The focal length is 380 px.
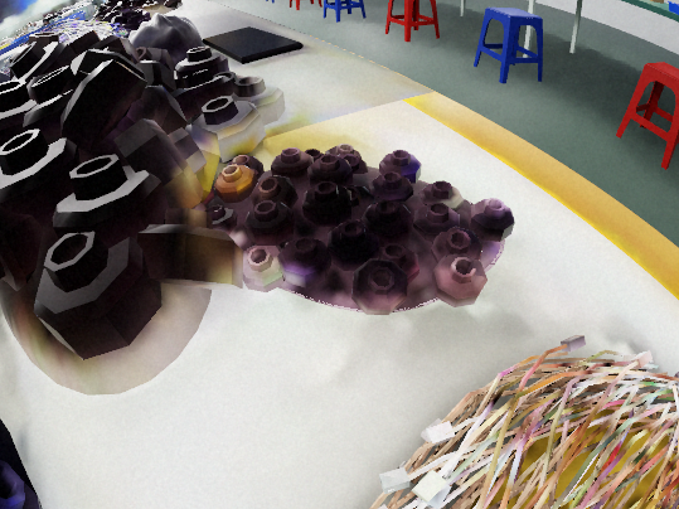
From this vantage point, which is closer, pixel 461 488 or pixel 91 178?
pixel 461 488

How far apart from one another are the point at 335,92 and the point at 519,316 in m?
0.237

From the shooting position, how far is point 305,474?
10.5cm

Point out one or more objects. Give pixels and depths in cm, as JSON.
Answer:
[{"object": "black rectangular slab", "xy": [261, 43], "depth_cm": 40.7}]

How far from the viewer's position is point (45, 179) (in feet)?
0.362

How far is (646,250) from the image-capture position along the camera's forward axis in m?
0.157

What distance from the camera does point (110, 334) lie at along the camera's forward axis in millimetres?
106

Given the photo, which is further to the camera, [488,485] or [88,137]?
[88,137]

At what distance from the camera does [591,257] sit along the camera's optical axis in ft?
0.515

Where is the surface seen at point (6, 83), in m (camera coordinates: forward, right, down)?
(0.123, -0.162, -0.078)

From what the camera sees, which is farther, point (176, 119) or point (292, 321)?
point (176, 119)

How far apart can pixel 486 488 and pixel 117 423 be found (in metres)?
0.121

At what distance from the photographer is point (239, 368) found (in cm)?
13.2

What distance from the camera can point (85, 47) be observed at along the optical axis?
0.167 meters

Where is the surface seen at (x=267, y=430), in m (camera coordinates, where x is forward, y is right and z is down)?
(0.116, -0.023, 0.058)

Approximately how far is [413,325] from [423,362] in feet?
0.052

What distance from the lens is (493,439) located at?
0.299 feet

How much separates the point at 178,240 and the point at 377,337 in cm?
7.9
